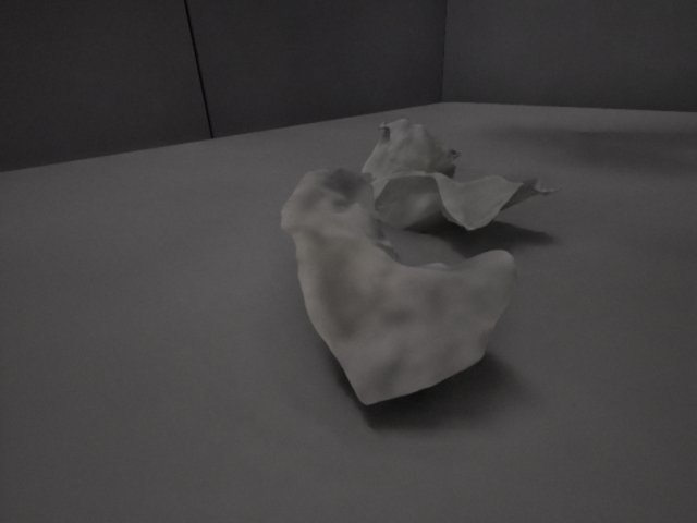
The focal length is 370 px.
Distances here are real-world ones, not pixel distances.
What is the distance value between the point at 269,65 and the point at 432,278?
41.2 cm

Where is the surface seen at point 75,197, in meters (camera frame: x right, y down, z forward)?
(-0.161, -0.038, 0.218)

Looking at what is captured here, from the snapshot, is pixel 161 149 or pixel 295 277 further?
pixel 161 149

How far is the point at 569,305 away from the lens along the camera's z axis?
0.10 meters

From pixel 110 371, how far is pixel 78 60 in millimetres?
326

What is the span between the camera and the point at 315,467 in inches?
2.55

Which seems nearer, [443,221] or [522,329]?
[522,329]

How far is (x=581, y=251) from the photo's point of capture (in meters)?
0.13

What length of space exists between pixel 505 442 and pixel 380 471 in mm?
24

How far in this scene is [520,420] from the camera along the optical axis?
0.07 meters

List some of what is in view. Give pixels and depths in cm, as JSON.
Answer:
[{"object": "crumpled white tissue", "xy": [384, 332], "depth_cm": 6.8}]

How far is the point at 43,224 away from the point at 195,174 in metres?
0.10

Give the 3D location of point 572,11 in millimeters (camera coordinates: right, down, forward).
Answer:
(266, -298, 440)

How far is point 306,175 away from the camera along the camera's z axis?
0.11 metres

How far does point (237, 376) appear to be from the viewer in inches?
3.34

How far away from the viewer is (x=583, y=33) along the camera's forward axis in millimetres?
439

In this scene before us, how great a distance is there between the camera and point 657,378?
0.258 feet

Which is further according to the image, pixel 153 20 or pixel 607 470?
pixel 153 20
